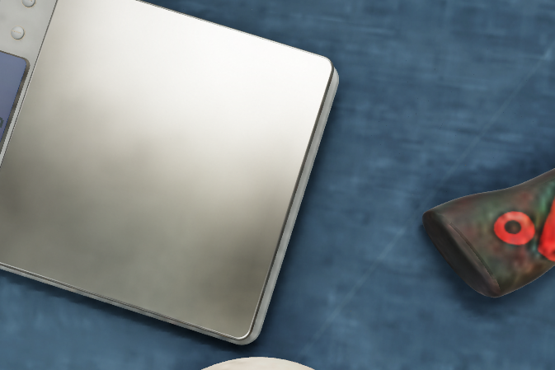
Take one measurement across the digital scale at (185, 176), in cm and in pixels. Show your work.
Physical size ~ 10.0 cm
Opposite edges: (85, 295), (176, 10)
Size in pixels = sqrt((176 - 85)**2 + (295 - 10)**2) = 299 px
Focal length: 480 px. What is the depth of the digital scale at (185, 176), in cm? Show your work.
Distance = focal length * physical size / size in pixels = 480 * 10.0 / 299 = 16.1 cm
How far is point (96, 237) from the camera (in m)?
0.16
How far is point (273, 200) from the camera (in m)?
0.16
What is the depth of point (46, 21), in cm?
17.1
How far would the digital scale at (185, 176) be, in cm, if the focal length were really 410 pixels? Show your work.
Distance = focal length * physical size / size in pixels = 410 * 10.0 / 299 = 13.7 cm
